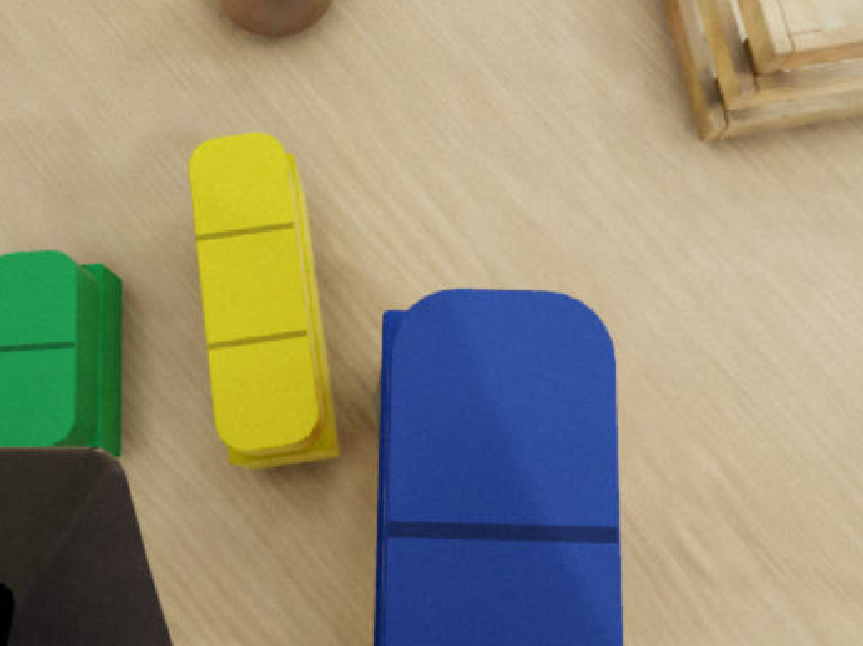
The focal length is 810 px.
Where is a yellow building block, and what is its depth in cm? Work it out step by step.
Pixel: (277, 354)
Edges: (236, 135), (280, 465)
Size in pixels = sqrt((280 - 236)^2 + (465 - 135)^2) = 333 px
Real size ≈ 9.8 cm
Distance from the camera = focal length * real size / size in pixels = 810 * 9.8 / 333 = 23.8 cm
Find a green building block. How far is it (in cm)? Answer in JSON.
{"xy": [70, 328], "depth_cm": 24.2}
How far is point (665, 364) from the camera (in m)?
0.28
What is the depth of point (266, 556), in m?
0.27
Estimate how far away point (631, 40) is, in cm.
30.6
